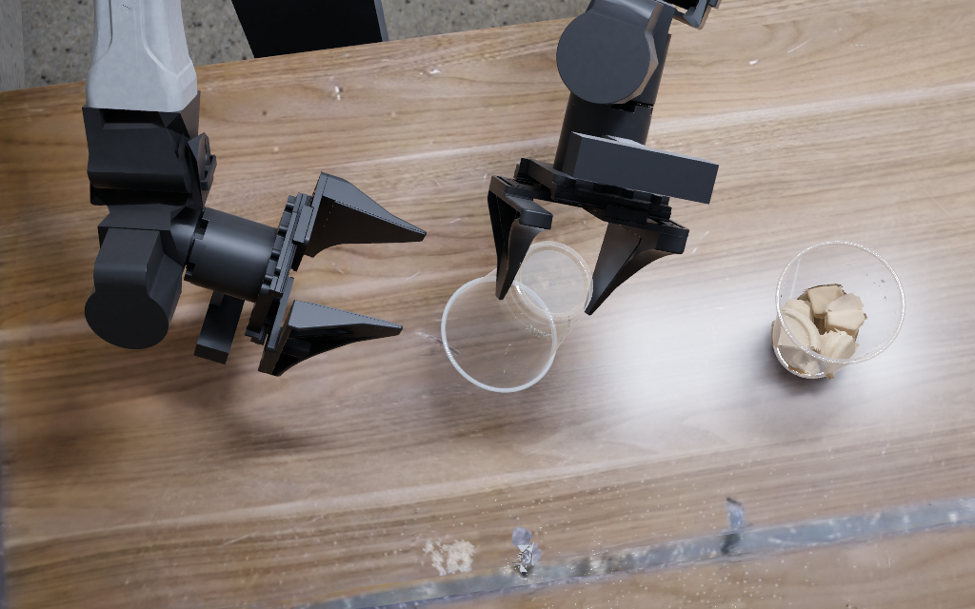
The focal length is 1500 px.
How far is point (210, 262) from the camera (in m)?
1.059
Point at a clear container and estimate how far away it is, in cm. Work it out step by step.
Location: (809, 267)
Edges: (772, 329), (899, 278)
Size in the image = sqrt((899 - 772)^2 + (329 - 278)^2) = 137 px
Actual size ≈ 10.9 cm
Depth = focal length * actual size / size in the image = 1500 * 10.9 / 137 = 119.3 cm
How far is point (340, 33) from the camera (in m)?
1.603
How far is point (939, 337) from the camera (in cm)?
121.6
